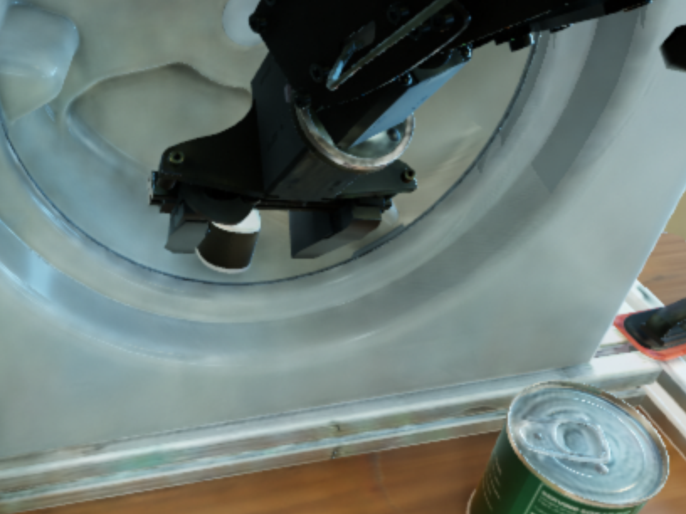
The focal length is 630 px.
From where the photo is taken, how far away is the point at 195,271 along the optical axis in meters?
0.33

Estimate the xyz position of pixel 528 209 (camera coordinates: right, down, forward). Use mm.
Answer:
(85, -22, 316)

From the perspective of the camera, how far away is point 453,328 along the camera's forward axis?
339 millimetres

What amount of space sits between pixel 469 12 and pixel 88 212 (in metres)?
0.22

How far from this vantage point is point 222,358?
30.6cm

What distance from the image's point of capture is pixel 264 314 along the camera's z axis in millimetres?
330

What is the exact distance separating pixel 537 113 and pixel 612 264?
93mm

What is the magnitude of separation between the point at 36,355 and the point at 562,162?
25.3cm

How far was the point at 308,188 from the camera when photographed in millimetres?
222

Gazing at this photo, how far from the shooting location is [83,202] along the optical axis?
0.976 ft

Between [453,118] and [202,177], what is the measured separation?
0.18 m

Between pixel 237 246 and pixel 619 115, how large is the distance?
0.18 meters

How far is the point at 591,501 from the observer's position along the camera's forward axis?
0.897ft

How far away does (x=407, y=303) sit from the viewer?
33.2cm

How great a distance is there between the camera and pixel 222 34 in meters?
0.32

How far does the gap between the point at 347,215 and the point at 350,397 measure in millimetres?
133

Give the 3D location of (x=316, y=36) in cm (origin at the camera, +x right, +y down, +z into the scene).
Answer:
(-0.7, -5.4, 16.0)

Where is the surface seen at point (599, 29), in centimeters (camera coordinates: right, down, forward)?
(10.2, -9.3, 28.4)
